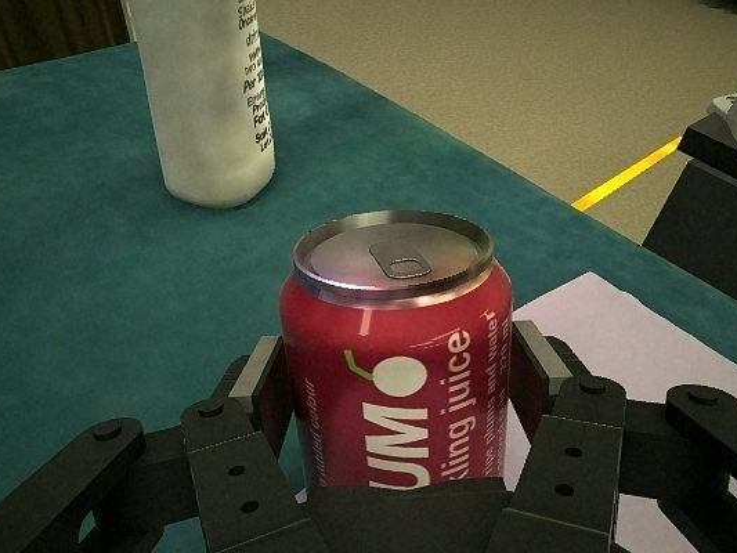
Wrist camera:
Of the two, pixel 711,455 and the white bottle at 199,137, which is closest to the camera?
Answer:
pixel 711,455
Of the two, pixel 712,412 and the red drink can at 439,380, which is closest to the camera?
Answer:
pixel 712,412
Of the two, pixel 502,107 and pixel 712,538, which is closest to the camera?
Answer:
pixel 712,538
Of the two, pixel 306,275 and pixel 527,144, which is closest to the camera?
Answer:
pixel 306,275
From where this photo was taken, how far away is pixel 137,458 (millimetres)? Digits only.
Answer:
102
